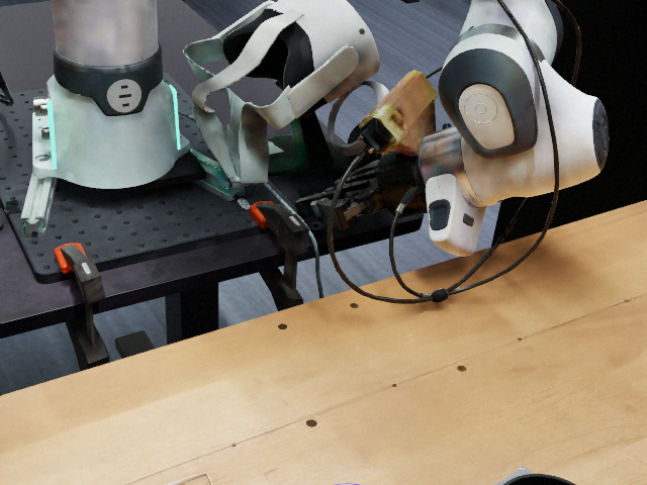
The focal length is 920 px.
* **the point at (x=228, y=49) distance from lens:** 110.4 cm
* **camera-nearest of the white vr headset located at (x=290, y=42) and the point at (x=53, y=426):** The point at (x=53, y=426)
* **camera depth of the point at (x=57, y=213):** 104.0 cm
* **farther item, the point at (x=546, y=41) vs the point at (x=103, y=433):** The point at (x=546, y=41)
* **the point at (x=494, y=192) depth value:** 91.1 cm
